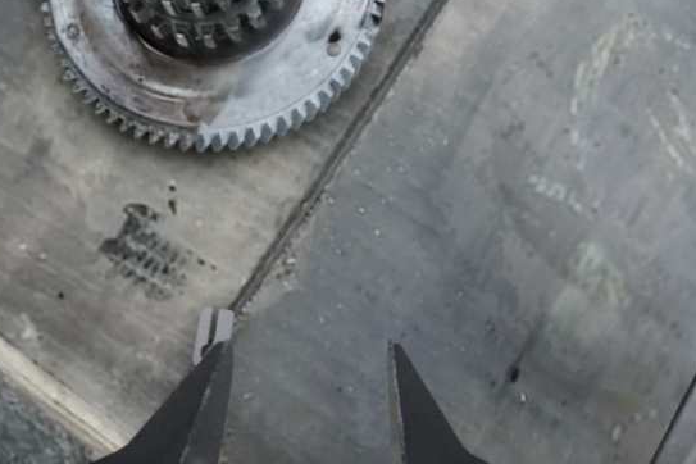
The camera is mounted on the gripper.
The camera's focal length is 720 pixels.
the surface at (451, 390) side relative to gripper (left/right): right
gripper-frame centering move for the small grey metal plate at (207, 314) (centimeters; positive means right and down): (-4.1, 6.7)
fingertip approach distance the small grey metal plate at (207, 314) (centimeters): 10.7
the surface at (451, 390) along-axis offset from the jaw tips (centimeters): 9.6
